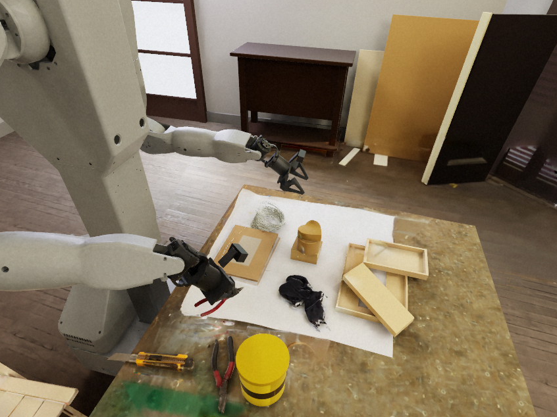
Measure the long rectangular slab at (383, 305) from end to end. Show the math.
True span: about 23.1 cm
Opposite edges: (352, 269), (404, 328)
Span in the image = sqrt((404 - 352)^2 + (328 - 269)^2) = 79 px
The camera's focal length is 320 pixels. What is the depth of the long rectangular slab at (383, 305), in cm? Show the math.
Depth = focal length * true span / span in the image = 320 * 23.1 / 79 = 93.6 cm
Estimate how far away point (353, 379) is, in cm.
79.1
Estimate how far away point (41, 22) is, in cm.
66.5
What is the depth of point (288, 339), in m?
0.87
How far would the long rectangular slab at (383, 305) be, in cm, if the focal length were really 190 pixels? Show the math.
Depth = focal length * true span / span in the image = 190 * 23.1 / 79 = 55.6 cm
